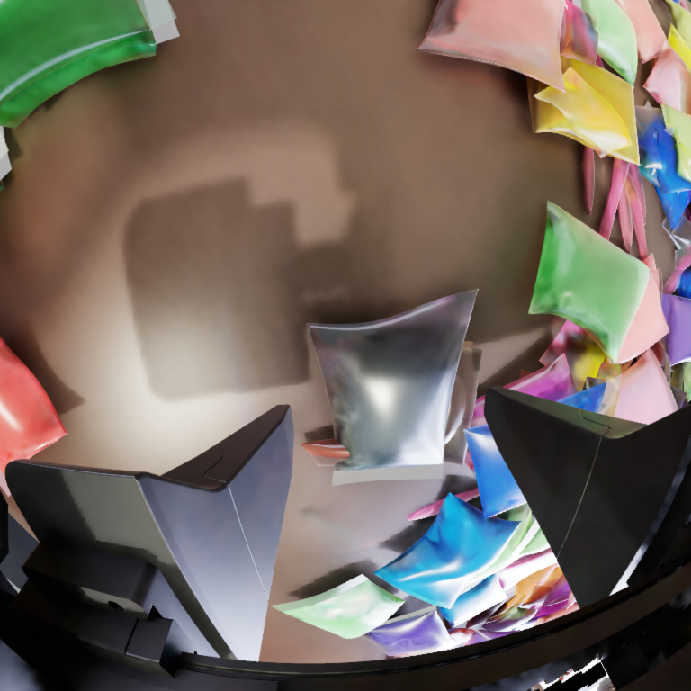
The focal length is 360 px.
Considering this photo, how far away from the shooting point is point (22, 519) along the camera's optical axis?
114mm

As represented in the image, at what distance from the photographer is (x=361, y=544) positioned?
0.160 meters

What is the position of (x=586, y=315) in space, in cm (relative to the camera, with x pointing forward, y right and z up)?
(12.2, 9.9, 1.2)

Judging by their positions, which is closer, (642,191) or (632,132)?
(632,132)

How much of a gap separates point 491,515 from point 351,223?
0.456 ft

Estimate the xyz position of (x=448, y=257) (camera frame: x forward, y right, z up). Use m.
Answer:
(0.127, 0.039, 0.033)

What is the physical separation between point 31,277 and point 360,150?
0.418ft

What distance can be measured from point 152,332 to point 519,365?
15.2 cm

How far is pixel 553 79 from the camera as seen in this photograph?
0.296 ft

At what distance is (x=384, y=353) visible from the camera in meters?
0.109

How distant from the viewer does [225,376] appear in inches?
4.74

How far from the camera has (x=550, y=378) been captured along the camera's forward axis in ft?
0.432

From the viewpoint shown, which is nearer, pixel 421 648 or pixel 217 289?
pixel 217 289

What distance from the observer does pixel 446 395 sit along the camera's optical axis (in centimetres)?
11.6

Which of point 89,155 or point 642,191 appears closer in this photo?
point 89,155

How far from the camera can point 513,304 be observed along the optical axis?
139 mm

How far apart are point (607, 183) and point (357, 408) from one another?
0.169 metres
